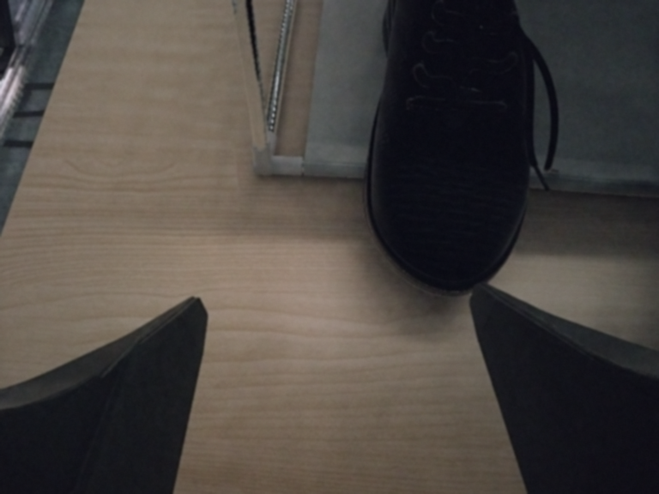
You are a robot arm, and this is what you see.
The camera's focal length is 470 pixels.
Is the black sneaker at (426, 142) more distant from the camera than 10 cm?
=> yep
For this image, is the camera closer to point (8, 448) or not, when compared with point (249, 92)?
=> yep
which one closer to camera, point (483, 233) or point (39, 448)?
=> point (39, 448)
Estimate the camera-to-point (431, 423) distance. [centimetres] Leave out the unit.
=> 26.2
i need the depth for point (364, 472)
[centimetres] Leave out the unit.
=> 25.1
